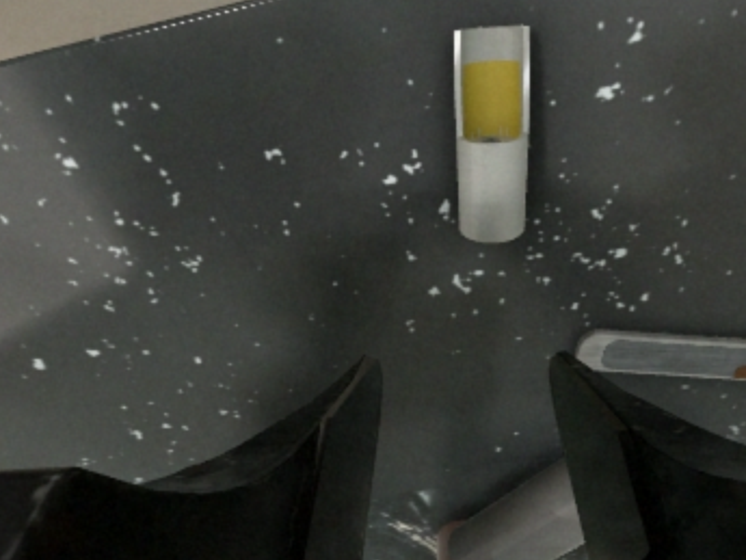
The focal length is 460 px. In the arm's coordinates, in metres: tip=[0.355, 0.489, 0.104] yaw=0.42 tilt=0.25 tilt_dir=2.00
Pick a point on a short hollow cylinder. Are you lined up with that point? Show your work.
Short hollow cylinder: at (478, 68)
Spot straight below the gripper: (457, 280)
Error right in the image ~ 0.008 m
Error up in the image ~ 0.075 m
Image right, in the arm's axes = (cos(yaw), sin(yaw)) = (cos(0.42), sin(0.42)) = (0.913, 0.408)
Image up, in the arm's axes = (-sin(yaw), cos(yaw)) = (-0.408, 0.913)
Move = error right * image right + error up * image up = 0.008 * (0.913, 0.408) + 0.075 * (-0.408, 0.913) = (-0.023, 0.072) m
New position = tip + move = (0.355, 0.489) + (-0.023, 0.072) = (0.332, 0.561) m
Distance to move = sqrt((-0.023)**2 + 0.072**2) = 0.076 m
Lined up (within 0.02 m)? 0.076 >= 0.02, so no
